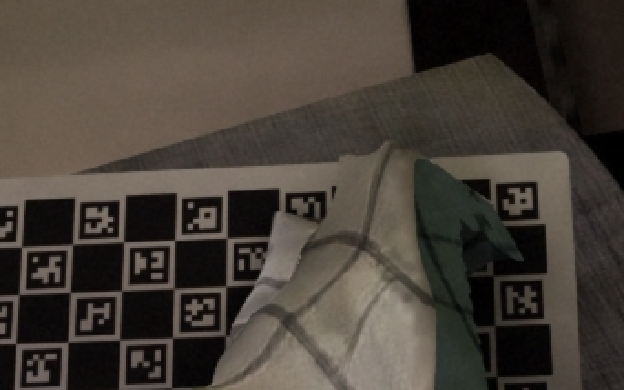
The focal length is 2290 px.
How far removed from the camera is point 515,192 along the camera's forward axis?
868mm

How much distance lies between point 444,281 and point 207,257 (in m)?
0.123

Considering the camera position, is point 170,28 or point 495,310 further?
point 170,28

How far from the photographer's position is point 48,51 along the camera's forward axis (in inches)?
42.17

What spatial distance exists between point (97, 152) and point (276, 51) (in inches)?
4.24

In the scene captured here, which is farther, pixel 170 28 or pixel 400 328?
pixel 170 28

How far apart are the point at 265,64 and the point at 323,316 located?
1.053 ft

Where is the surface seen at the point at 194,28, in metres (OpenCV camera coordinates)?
(-0.055, -0.078, 1.067)

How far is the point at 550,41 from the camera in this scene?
1962 mm

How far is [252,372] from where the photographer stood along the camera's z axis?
0.781 m

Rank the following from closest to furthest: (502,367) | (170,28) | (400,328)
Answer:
(400,328), (502,367), (170,28)

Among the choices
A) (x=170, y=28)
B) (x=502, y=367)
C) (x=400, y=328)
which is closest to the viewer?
(x=400, y=328)

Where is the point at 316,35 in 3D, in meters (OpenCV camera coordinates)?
(0.002, -0.075, 1.077)

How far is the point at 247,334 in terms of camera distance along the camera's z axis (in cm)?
79.9

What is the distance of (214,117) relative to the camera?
3.646 feet

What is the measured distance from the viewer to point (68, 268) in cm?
87.4

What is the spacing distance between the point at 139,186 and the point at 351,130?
12.8 centimetres

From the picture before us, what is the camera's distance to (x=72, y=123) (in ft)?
3.631

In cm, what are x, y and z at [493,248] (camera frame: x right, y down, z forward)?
(6.5, 1.9, 82.4)

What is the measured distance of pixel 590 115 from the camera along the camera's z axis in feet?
5.975

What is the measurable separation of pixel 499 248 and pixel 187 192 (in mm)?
131

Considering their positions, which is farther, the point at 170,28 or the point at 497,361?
the point at 170,28

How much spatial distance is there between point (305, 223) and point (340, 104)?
0.144m
